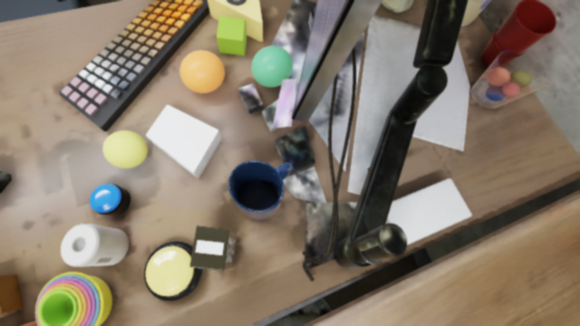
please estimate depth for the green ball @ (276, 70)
approx. 53.4 centimetres
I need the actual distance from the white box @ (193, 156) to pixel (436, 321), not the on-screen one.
approx. 45.8 centimetres
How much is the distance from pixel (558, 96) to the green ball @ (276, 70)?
approx. 58.2 centimetres
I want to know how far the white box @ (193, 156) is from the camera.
approx. 50.0 centimetres
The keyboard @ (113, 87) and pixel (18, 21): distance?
approx. 26.9 centimetres
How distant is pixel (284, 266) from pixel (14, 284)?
approx. 40.9 centimetres
